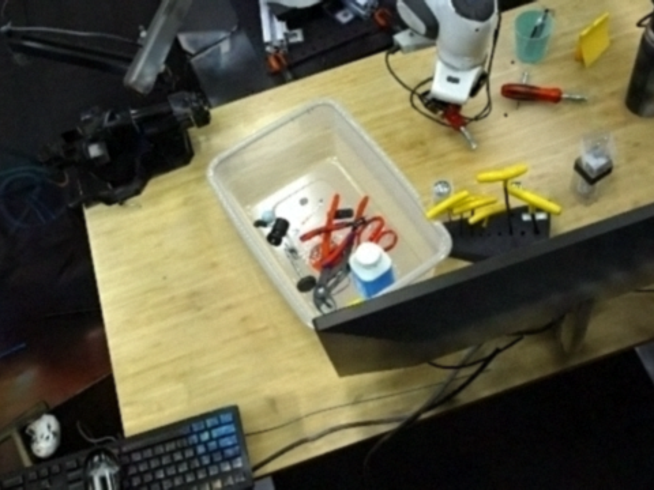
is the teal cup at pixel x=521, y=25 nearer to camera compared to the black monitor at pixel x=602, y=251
no
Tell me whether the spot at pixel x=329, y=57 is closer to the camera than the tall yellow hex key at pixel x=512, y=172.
no
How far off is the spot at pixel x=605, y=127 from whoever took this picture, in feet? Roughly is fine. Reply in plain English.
Roughly 5 ft.
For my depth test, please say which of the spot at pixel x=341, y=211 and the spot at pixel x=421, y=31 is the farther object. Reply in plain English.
The spot at pixel x=341, y=211 is the more distant one.
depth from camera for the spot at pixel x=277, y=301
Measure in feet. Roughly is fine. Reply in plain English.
5 ft or so.
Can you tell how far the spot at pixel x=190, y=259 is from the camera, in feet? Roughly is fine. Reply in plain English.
Roughly 5 ft from the viewpoint.
